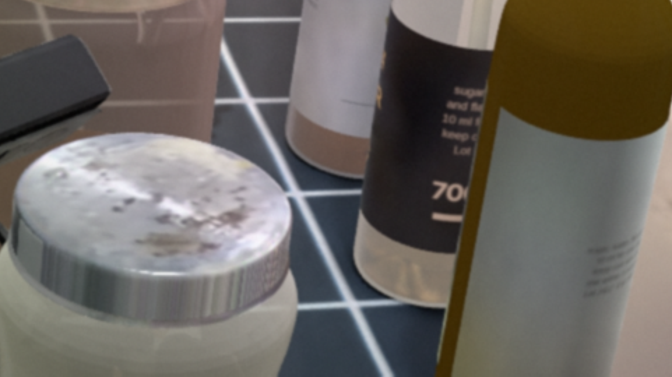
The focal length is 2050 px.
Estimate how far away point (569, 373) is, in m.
0.835
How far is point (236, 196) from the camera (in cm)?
61.9
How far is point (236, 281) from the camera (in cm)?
58.7
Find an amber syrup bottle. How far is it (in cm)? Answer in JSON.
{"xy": [542, 238], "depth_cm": 80.6}
